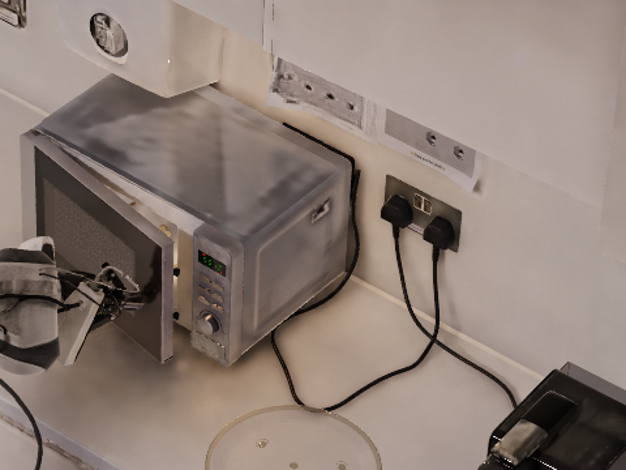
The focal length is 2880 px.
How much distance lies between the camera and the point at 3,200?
15.886 feet

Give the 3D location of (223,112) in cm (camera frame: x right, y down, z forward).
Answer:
(-14.4, -19.6, 463.5)

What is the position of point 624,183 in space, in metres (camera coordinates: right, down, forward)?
(0.402, -0.067, 3.720)

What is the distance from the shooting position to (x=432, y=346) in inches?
181.53

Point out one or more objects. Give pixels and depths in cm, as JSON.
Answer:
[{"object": "power plug", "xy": [390, 213], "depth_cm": 455.1}, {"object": "socket", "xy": [406, 189], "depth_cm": 453.6}]

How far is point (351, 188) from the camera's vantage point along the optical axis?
15.144 ft

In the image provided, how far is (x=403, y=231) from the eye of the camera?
459.3 centimetres

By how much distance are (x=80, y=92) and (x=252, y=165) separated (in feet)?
1.694

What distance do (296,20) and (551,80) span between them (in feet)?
1.394

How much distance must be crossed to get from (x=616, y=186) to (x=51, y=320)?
93.2 cm

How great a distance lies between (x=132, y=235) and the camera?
443.2cm

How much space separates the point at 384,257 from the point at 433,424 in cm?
32.4

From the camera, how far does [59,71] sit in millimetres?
4938

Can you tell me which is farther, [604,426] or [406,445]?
[406,445]

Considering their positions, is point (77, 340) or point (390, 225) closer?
point (77, 340)

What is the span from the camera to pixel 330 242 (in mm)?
4617

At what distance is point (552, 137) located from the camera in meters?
3.866

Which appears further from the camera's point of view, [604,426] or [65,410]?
[65,410]
